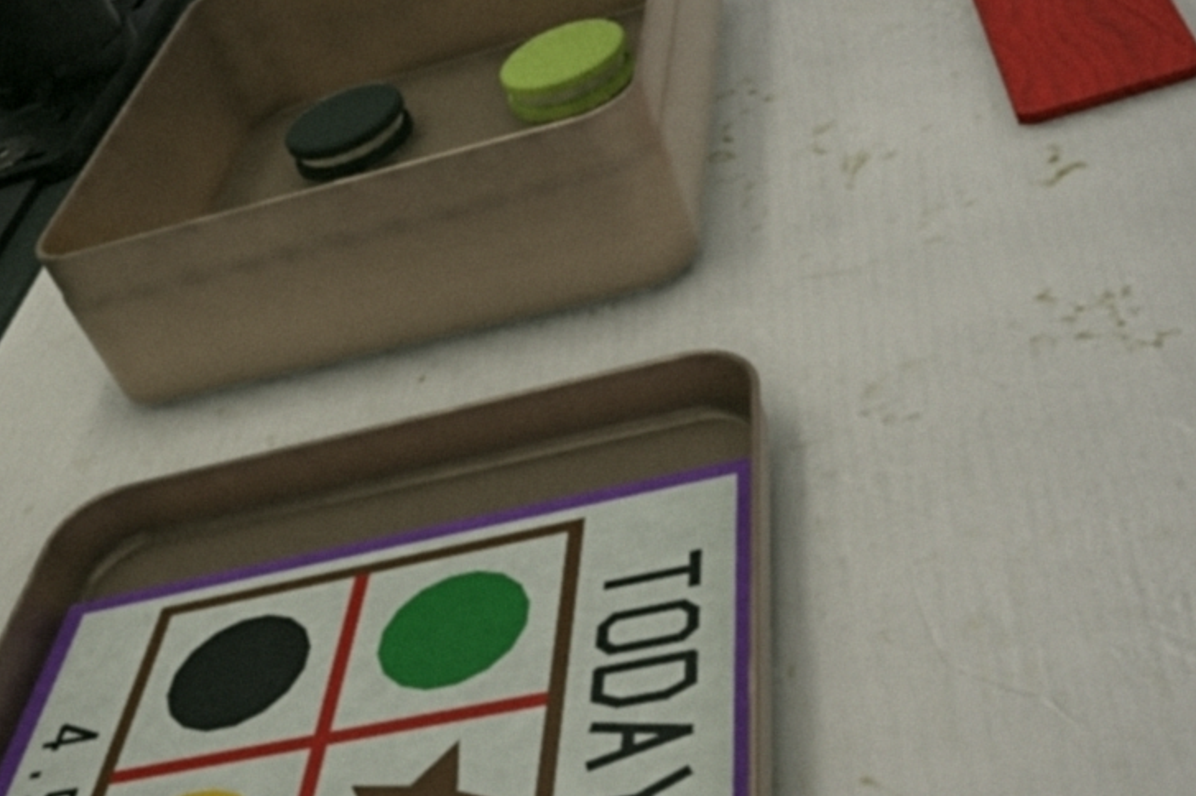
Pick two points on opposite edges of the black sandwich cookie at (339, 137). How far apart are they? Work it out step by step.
Real size ~ 4.2 cm
Endpoints: (294, 160), (404, 105)
Apparent size = sqrt((404 - 294)**2 + (160 - 105)**2) = 123 px
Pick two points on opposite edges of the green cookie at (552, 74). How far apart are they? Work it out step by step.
Real size ~ 4.5 cm
Endpoints: (507, 90), (629, 49)
Apparent size = sqrt((629 - 507)**2 + (90 - 49)**2) = 129 px
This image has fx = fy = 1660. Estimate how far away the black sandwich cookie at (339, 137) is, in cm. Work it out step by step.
Depth = focal length * real size / apparent size = 1660 * 4.2 / 123 = 56.7 cm
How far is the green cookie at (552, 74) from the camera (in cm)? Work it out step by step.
Depth = focal length * real size / apparent size = 1660 * 4.5 / 129 = 57.9 cm
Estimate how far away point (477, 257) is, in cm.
45.3
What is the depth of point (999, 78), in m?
0.476
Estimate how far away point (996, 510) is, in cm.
34.6
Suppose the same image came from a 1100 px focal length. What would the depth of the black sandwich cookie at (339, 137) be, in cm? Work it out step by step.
Depth = focal length * real size / apparent size = 1100 * 4.2 / 123 = 37.6 cm
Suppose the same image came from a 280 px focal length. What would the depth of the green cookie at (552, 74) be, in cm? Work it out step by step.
Depth = focal length * real size / apparent size = 280 * 4.5 / 129 = 9.8 cm
